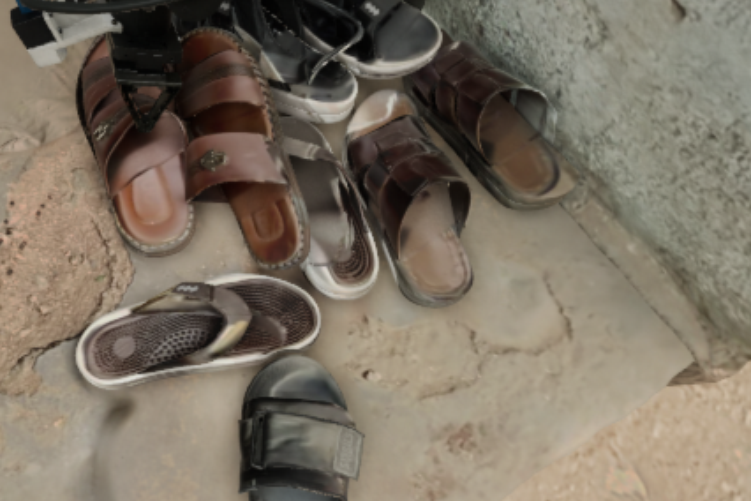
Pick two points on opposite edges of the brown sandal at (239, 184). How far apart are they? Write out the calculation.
Actual size ≈ 29.7 cm
Edge pixels: (193, 29), (265, 269)
Size in pixels = sqrt((265 - 193)^2 + (269 - 29)^2) = 251 px
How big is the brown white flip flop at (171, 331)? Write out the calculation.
Actual size ≈ 26.5 cm
Edge pixels: (76, 349), (316, 306)
Size in pixels = sqrt((316 - 76)^2 + (349 - 306)^2) = 244 px
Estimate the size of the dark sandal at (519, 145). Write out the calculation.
Actual size ≈ 23.9 cm
Edge pixels: (432, 58), (567, 193)
Size in pixels = sqrt((567 - 432)^2 + (193 - 58)^2) = 191 px
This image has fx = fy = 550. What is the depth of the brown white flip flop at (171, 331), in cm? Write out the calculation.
Depth = focal length * actual size / size in pixels = 550 * 26.5 / 244 = 59.7 cm
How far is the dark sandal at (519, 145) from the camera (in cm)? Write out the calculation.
Depth = focal length * actual size / size in pixels = 550 * 23.9 / 191 = 68.8 cm
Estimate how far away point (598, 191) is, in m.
0.69
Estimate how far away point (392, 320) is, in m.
0.65
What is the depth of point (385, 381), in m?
0.63
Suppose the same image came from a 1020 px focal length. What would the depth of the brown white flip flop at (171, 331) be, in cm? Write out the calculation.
Depth = focal length * actual size / size in pixels = 1020 * 26.5 / 244 = 110.8 cm
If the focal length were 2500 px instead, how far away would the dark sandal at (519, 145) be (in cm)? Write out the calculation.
Depth = focal length * actual size / size in pixels = 2500 * 23.9 / 191 = 312.8 cm
